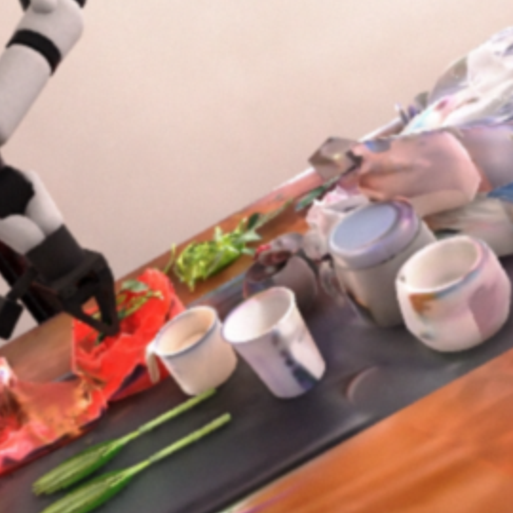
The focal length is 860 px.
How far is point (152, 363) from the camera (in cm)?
94.0
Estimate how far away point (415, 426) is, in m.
0.707
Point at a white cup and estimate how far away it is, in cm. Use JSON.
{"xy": [282, 363], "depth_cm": 81.1}
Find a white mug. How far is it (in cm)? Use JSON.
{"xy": [206, 358], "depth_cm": 89.3}
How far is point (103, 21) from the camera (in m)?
2.642
